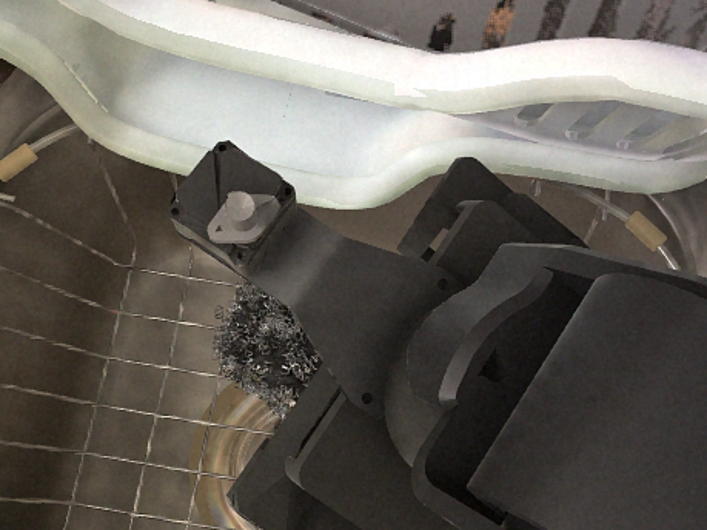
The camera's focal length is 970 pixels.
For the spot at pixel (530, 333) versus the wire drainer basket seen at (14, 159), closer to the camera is the spot at pixel (530, 333).
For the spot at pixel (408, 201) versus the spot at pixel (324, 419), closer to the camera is the spot at pixel (324, 419).
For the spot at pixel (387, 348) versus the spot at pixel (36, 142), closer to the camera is the spot at pixel (387, 348).
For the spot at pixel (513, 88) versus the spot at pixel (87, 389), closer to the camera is the spot at pixel (513, 88).
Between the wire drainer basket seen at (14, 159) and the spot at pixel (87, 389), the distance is 180 millimeters.
